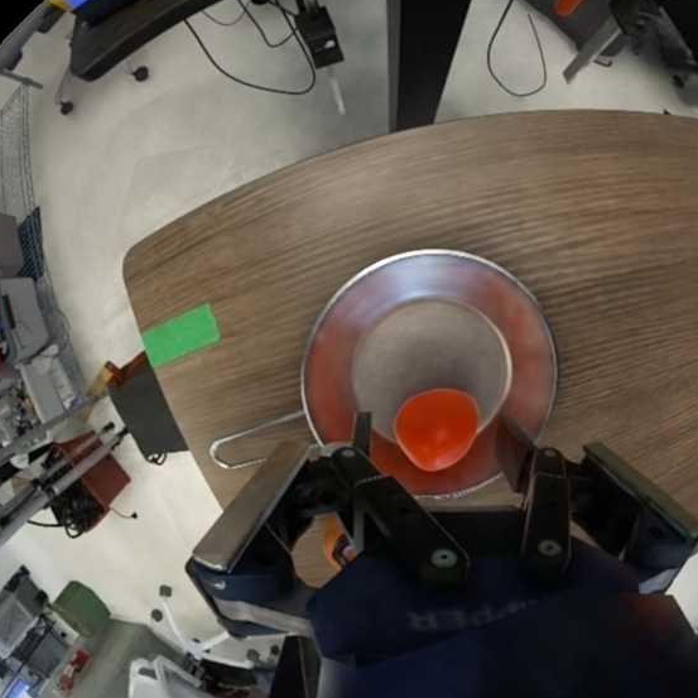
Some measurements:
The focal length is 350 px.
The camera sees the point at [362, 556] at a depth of 2.8 in.
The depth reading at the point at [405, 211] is 6.8 in.
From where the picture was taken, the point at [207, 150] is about 33.0 in away.
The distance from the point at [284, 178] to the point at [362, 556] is 7.2 in.
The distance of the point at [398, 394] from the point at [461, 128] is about 6.2 in.
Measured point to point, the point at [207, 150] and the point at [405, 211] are 37.2 in apart.
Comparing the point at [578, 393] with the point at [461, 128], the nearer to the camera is the point at [461, 128].
